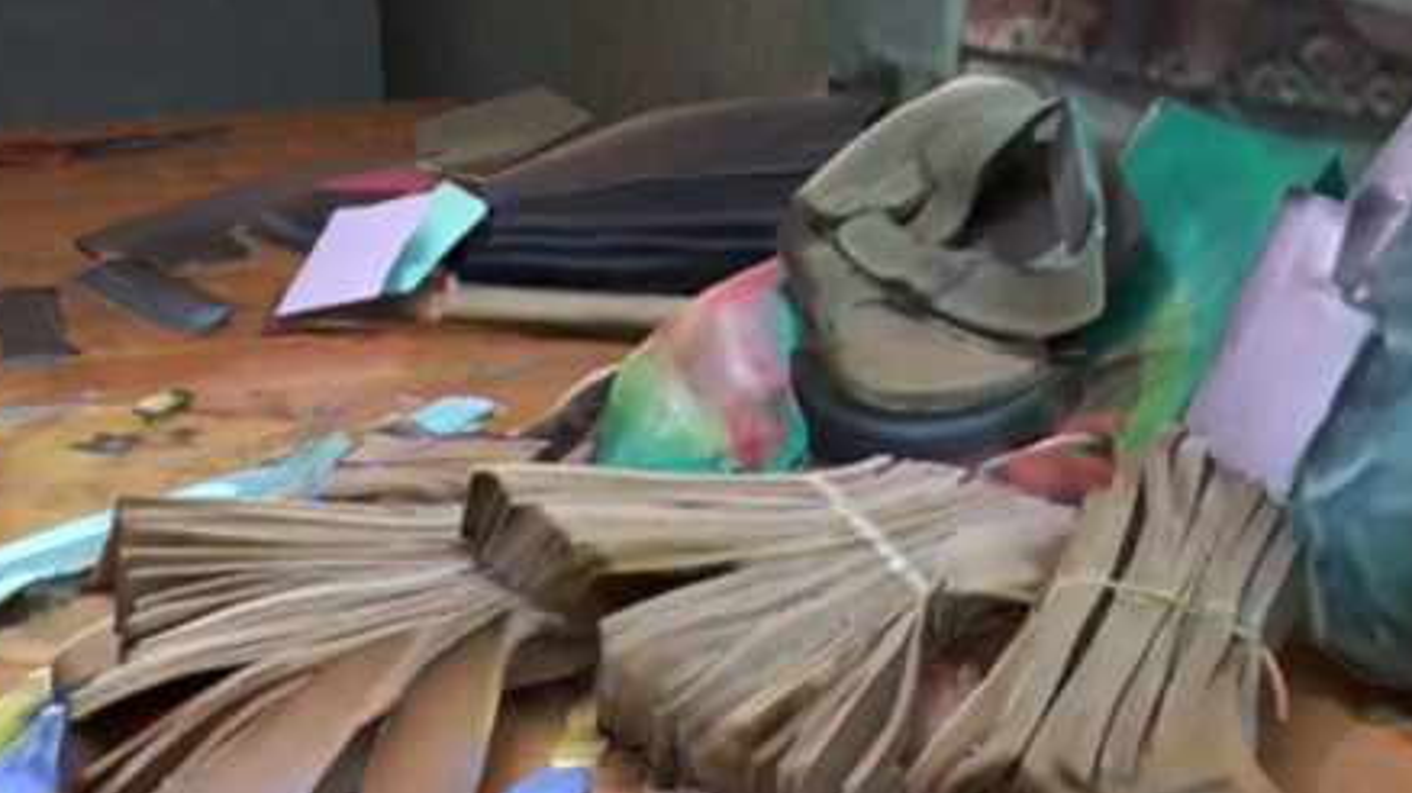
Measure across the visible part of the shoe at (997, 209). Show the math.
True size ≈ 9.2 cm
Edges: (896, 296), (1089, 130)
Size in pixels = sqrt((1089 - 896)^2 + (296 - 130)^2) = 255 px
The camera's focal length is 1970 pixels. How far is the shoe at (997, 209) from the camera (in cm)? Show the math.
Depth = focal length * true size / size in pixels = 1970 * 9.2 / 255 = 71.1 cm
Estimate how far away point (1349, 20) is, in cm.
77.7
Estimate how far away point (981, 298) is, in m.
0.68
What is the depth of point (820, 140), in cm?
111.0
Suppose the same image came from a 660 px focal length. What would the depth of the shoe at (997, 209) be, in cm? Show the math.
Depth = focal length * true size / size in pixels = 660 * 9.2 / 255 = 23.8 cm
